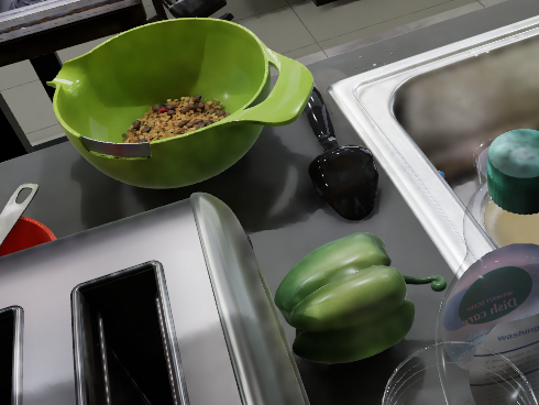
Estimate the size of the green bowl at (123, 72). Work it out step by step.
Actual size: about 18.5 cm
Edges: (78, 151), (271, 49)
Size in pixels = sqrt((271 - 78)^2 + (151 - 49)^2) = 218 px
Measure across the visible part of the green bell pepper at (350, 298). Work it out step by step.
Actual size: about 8.8 cm
Edges: (301, 358), (388, 254)
Size in pixels = sqrt((388 - 301)^2 + (358 - 254)^2) = 136 px
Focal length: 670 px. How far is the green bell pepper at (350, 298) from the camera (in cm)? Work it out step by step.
Distance = focal length * actual size / size in pixels = 670 * 8.8 / 136 = 43.4 cm
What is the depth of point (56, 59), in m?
1.752
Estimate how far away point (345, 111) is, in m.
0.668
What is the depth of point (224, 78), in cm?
67.6
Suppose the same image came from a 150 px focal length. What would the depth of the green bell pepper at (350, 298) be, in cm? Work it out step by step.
Distance = focal length * actual size / size in pixels = 150 * 8.8 / 136 = 9.7 cm
